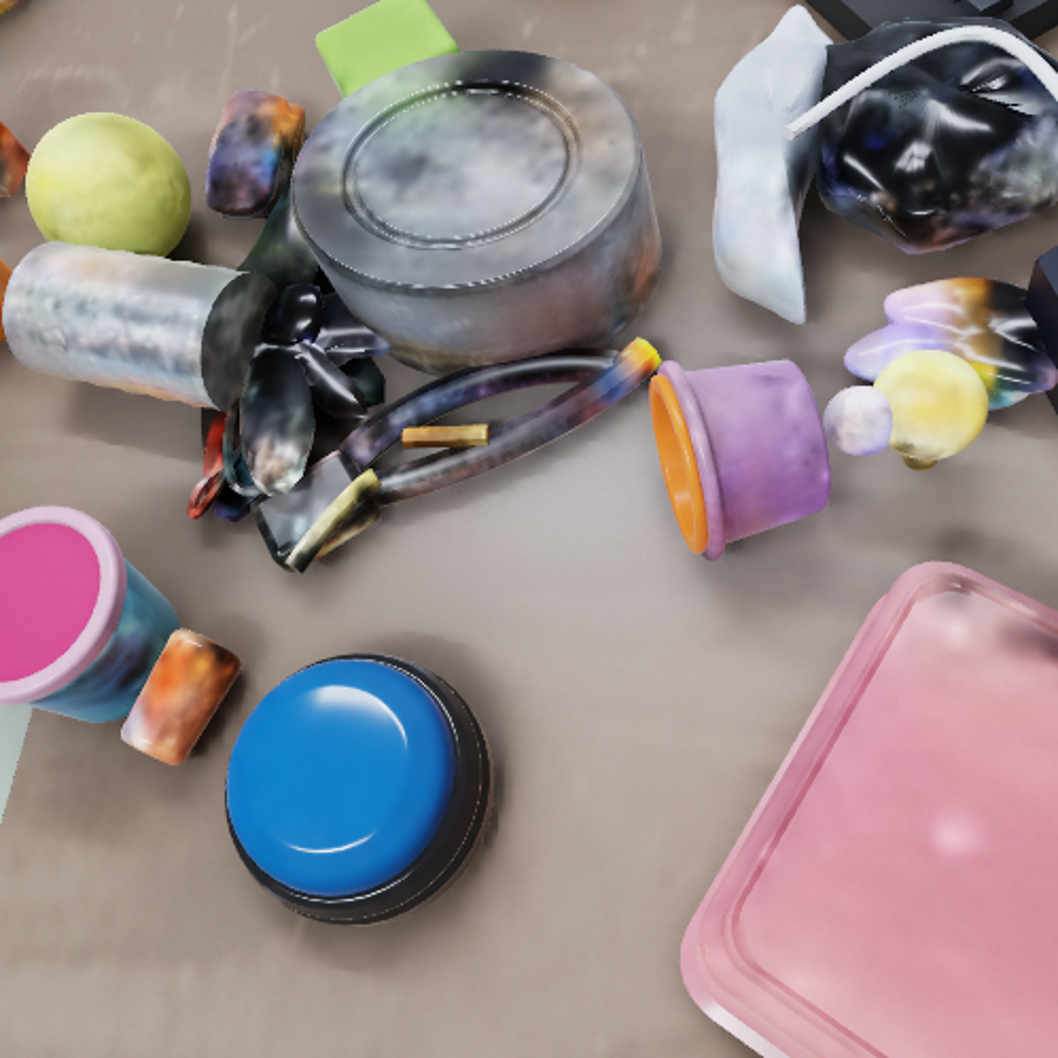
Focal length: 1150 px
**Would a 3.7 cm slot accommodate the blue buzzer widthwise? Write 1 for yes and 0 for no.**
0

**Edge to edge, how wide is the grey tub at column 465, row 191 (centimeters)?**
12.9

**Please compare the yellow toy and the grey tub at column 465, row 191 and say which is nearer to the camera.**
yellow toy

**How far does the blue buzzer lie from the point of view of this shot (centimeters)?**
34.8

**Please give distance of the grey tub at column 465, row 191 from the yellow toy at column 942, row 397. In centimeters, please.**
18.3

